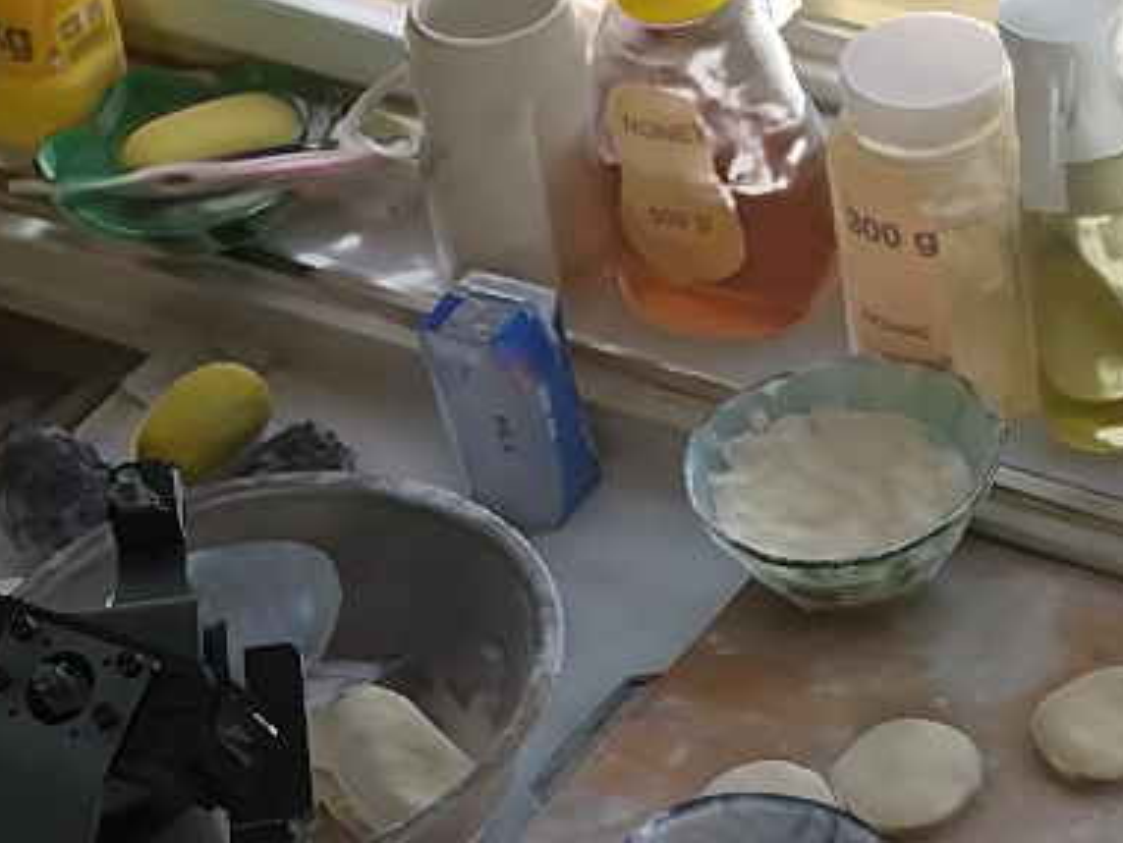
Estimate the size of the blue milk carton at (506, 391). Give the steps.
Real size ≈ 11.3 cm
Edges: (477, 271), (541, 530)
Size in the image = √((541 − 477)² + (530 − 271)²) = 267 px
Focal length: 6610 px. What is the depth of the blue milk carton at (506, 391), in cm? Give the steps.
Distance from the camera = focal length × real size ÷ size in the image = 6610 × 11.3 ÷ 267 = 279.7 cm
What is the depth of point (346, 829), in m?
2.628
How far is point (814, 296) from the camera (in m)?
2.804
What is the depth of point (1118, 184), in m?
2.650
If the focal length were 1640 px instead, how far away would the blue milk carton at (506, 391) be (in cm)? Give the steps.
Distance from the camera = focal length × real size ÷ size in the image = 1640 × 11.3 ÷ 267 = 69.4 cm
